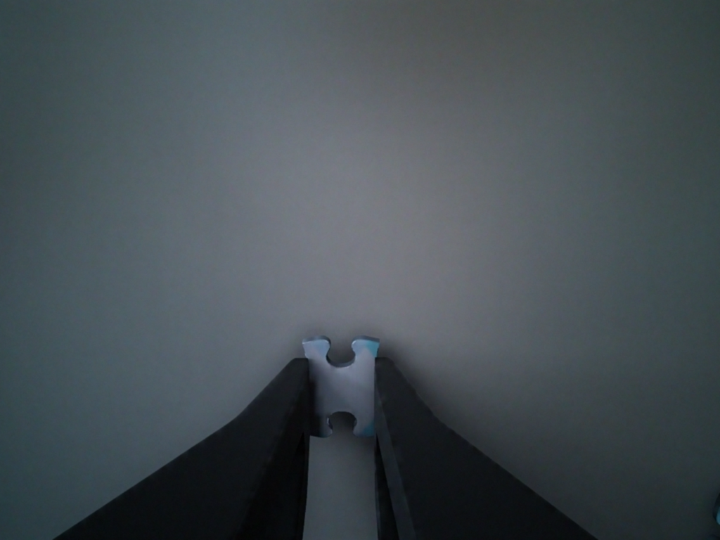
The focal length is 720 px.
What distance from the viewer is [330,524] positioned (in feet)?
0.510

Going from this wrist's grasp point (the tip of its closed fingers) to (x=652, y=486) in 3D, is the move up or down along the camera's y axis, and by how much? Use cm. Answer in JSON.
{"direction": "down", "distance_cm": 2.3}

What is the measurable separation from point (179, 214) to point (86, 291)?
2.5 cm

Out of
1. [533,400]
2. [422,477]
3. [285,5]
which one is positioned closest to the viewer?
[422,477]

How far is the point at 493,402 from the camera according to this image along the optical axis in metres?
0.146

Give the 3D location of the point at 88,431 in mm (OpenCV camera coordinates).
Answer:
(-56, 33, 149)

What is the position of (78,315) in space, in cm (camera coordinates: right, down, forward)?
(-5.5, 0.9, 14.0)

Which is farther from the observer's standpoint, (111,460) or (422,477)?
(111,460)

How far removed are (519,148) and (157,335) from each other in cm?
7.8

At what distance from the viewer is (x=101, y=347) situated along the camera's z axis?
0.468 ft

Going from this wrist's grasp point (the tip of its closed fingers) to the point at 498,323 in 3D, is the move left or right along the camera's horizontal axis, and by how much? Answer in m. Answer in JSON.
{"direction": "right", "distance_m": 0.030}

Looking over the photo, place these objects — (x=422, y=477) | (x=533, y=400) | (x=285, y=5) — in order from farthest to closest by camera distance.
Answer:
1. (x=533, y=400)
2. (x=285, y=5)
3. (x=422, y=477)

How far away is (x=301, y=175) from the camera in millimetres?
131

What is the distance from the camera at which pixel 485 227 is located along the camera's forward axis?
134 mm

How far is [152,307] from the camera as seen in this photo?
0.458ft

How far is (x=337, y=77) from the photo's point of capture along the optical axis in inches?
4.94

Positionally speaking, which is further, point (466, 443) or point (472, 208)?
point (472, 208)

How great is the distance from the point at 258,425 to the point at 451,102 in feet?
0.214

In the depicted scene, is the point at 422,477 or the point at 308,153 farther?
the point at 308,153

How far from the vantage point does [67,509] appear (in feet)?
0.509

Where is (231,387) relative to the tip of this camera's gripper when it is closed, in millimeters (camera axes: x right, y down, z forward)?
(-22, 2, 5)

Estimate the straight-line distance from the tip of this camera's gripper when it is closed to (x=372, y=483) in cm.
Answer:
2.7

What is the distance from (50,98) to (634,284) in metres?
0.113

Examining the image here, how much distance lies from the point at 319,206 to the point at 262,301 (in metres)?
0.022

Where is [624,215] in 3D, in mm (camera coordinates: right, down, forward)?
(49, -10, 133)

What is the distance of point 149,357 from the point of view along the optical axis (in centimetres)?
14.3

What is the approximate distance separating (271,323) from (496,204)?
0.049 metres
